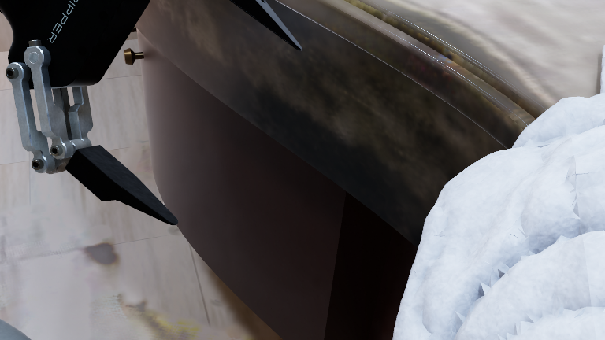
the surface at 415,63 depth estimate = 46.8 cm
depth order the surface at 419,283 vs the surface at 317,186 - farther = the surface at 317,186
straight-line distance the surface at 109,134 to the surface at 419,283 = 135.7 cm
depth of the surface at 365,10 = 50.1 cm
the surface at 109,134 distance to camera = 157.9 cm
